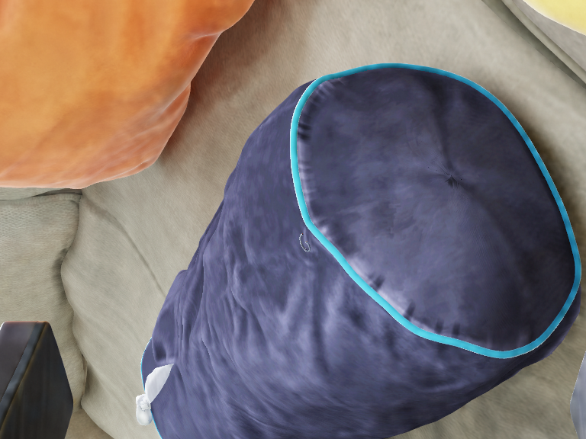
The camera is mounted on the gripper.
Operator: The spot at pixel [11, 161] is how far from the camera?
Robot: 55.2 cm
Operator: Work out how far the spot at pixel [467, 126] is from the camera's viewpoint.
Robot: 34.1 cm
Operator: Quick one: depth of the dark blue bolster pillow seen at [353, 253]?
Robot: 32.4 cm
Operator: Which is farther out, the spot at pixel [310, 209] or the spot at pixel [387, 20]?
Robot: the spot at pixel [387, 20]
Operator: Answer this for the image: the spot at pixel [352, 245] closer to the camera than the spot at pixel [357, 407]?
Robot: yes
